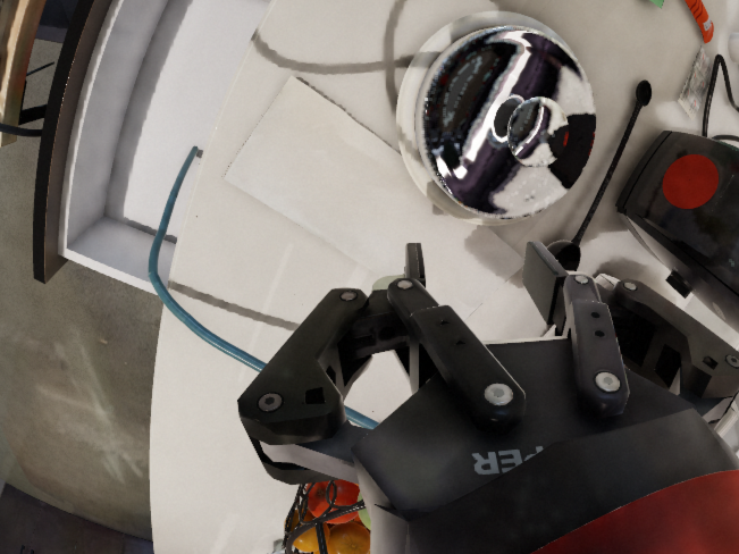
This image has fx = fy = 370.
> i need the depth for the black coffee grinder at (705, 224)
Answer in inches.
about 7.0 inches
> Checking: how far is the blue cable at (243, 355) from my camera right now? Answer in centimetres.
about 24.3 centimetres
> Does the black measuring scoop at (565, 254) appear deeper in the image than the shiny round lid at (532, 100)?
yes
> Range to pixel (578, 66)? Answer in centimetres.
about 18.1 centimetres
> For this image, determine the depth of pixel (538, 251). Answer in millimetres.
about 141 millimetres
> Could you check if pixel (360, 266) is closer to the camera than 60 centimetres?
yes
